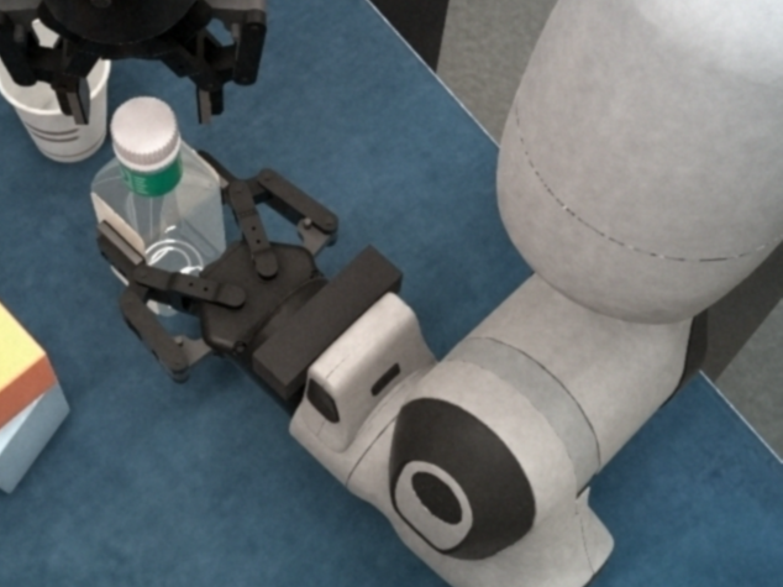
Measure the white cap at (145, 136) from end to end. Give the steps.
Real size ≈ 3.8 cm
Edge pixels: (138, 97), (151, 164)
Size in pixels = √((151 − 138)² + (164 − 97)²) = 68 px
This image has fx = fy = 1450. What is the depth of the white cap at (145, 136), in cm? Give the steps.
Distance = focal length × real size / size in pixels = 1450 × 3.8 / 68 = 81.0 cm
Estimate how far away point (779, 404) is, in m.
1.732
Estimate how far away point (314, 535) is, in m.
0.901
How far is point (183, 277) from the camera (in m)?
0.848
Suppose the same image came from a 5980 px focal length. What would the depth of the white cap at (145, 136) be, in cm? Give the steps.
Distance = focal length × real size / size in pixels = 5980 × 3.8 / 68 = 334.2 cm
